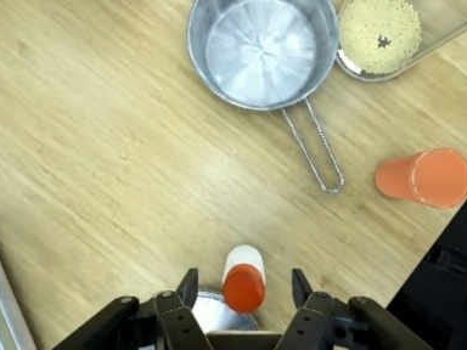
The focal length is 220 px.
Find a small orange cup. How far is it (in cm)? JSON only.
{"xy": [451, 180], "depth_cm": 16.2}
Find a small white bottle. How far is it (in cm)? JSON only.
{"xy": [238, 258], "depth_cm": 16.6}
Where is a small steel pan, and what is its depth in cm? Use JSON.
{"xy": [305, 40], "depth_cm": 20.2}
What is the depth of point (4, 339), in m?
0.174
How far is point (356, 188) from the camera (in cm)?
20.0
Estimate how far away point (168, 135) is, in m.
0.201
